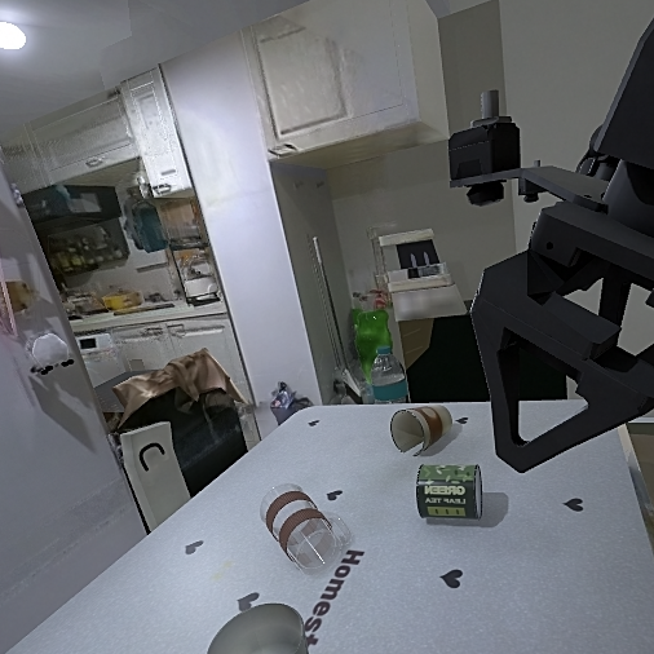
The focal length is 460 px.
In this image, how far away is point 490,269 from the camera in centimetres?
15.4

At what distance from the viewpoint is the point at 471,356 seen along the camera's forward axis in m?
1.92

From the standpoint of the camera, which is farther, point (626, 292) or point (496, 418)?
point (626, 292)

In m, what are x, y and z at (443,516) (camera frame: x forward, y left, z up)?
(0.559, -0.159, -0.253)

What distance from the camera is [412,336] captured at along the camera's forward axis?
6.630ft

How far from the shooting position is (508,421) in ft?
0.58

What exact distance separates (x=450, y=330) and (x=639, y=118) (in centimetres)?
185.9

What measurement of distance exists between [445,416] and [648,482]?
20.49 inches

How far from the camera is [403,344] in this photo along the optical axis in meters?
2.05

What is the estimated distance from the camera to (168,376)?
4.912 ft

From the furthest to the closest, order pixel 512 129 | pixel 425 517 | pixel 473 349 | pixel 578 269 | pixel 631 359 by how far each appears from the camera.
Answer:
1. pixel 473 349
2. pixel 425 517
3. pixel 512 129
4. pixel 578 269
5. pixel 631 359

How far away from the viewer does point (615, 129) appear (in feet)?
0.47

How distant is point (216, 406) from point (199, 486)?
287 mm

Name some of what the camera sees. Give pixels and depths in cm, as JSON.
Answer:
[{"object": "white bag", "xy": [151, 458], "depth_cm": 134.5}, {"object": "green tin can", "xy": [445, 494], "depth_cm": 55.1}, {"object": "water bottle", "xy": [393, 387], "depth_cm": 200.9}, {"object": "clear mug", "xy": [281, 506], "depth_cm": 59.1}, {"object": "cream cup", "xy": [432, 429], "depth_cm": 76.7}]

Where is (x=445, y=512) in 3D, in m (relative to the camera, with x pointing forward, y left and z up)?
(0.553, -0.159, -0.245)

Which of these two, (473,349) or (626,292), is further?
(473,349)

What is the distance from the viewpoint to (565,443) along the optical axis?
0.514 feet

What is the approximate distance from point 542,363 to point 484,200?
1794 mm
